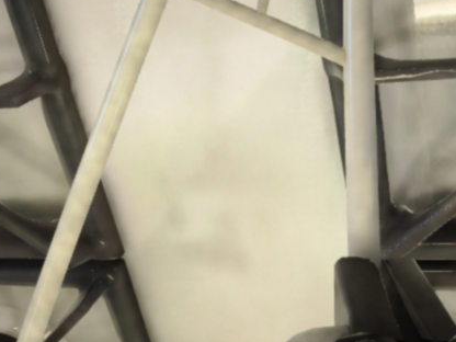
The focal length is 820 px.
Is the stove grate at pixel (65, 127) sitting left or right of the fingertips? left
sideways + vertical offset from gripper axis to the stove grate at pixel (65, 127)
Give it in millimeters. left by 115 / down by 22
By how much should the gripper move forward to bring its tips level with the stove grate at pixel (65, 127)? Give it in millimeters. 266
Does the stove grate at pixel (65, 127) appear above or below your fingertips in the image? above
